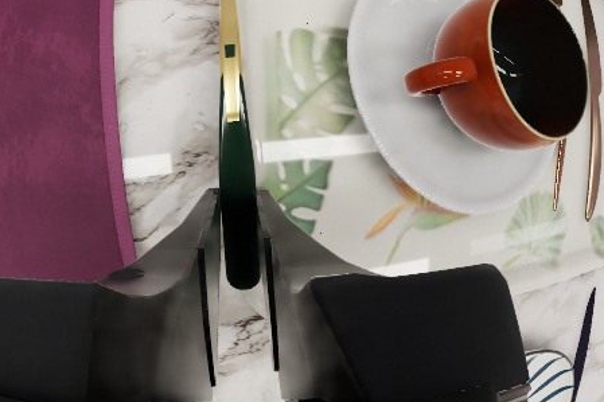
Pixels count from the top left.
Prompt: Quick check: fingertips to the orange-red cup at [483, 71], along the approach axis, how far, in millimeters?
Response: 28 millimeters.

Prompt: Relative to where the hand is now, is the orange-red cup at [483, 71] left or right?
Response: Right.

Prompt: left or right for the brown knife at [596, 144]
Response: Right.

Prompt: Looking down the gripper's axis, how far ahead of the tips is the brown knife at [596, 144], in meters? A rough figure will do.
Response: 0.05 meters.

